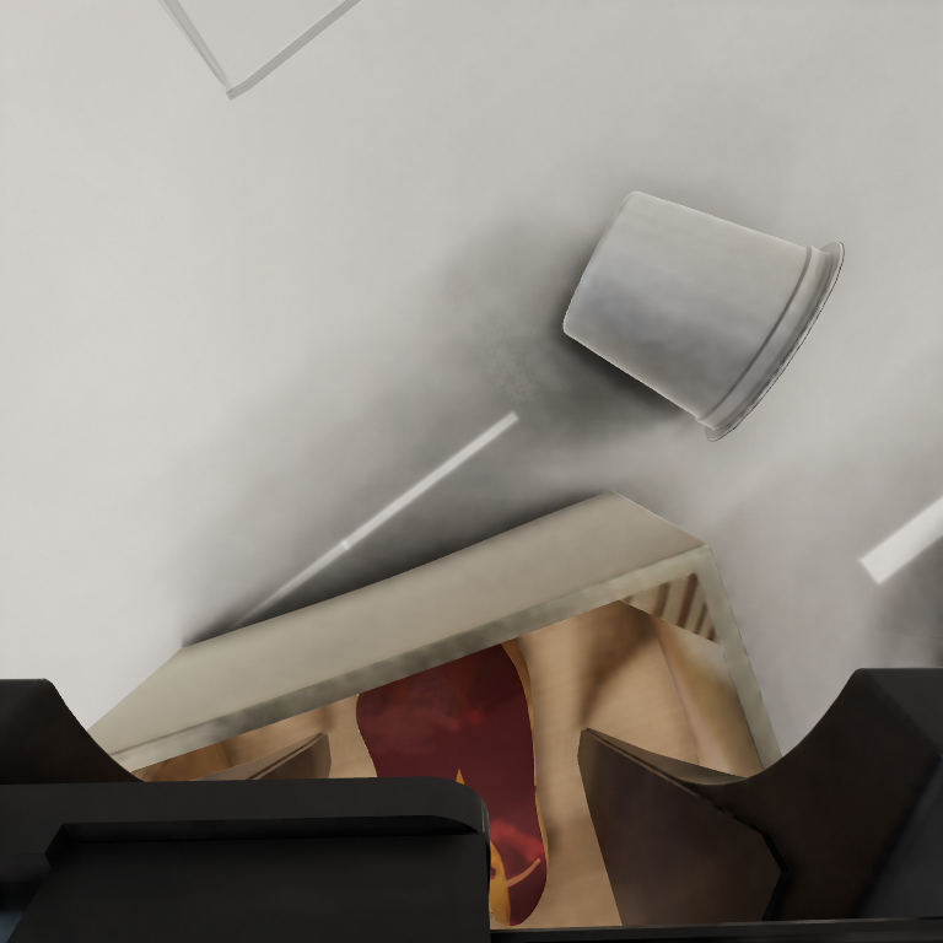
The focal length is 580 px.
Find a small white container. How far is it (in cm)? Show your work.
Pixel: (657, 298)
Endpoints: (600, 239), (795, 353)
Size in pixels = √((795 − 600)² + (353 − 239)²) = 226 px
True size ≈ 4.6 cm
Distance = focal length × true size ÷ size in pixels = 580 × 4.6 ÷ 226 = 11.8 cm
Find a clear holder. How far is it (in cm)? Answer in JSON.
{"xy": [267, 22], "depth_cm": 14.1}
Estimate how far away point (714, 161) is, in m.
0.16
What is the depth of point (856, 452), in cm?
16.6
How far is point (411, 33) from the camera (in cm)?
15.4
